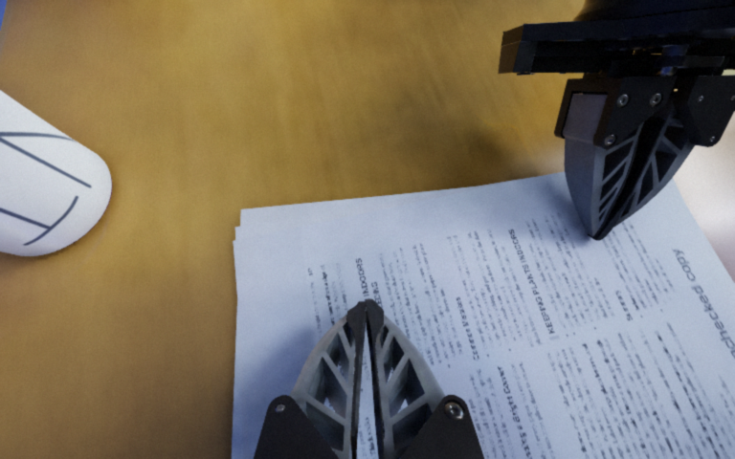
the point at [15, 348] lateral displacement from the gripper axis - 8.0 in left
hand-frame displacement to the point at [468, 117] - 3.0 in right / 3.2 in up / 4.9 in forward
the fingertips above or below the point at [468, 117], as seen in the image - below
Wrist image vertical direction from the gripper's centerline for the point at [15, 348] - down
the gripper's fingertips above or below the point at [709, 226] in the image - below
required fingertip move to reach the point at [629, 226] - 6.8 in right / 0.8 in up / 2.3 in forward
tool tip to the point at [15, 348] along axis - 0.3 in
